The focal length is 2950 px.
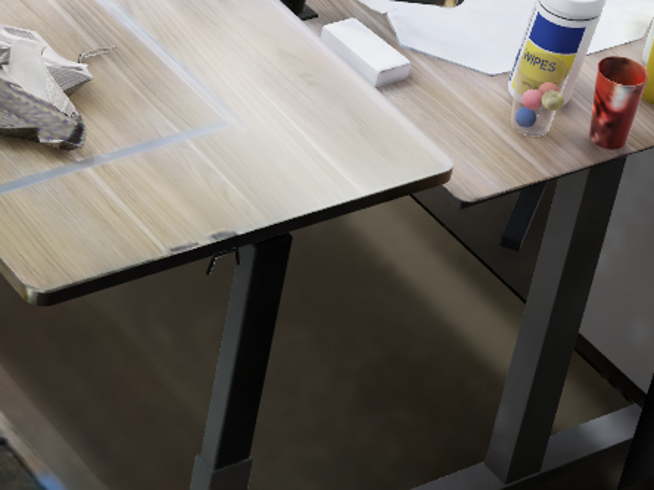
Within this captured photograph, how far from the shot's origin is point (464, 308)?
552.0 centimetres

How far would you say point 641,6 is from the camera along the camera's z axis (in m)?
4.912

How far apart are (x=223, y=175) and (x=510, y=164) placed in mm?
504

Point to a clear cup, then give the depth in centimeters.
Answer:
(535, 87), 449.5 centimeters

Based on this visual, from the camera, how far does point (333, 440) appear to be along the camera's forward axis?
16.936ft

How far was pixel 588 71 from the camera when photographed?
474.0cm

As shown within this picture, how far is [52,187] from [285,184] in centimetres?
34.1

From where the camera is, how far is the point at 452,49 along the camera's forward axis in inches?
185.71

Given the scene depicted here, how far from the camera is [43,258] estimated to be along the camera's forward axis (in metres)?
4.018

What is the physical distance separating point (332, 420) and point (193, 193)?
1.102 metres

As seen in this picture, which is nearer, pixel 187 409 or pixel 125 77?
pixel 125 77

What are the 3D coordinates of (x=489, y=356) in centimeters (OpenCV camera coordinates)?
(29.7, 20.4, 541.9)

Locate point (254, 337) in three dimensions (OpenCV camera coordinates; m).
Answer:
(-0.107, 0.136, 4.318)

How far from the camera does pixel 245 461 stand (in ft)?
14.715

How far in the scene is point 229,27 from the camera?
4.544 metres

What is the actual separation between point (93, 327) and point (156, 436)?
299mm
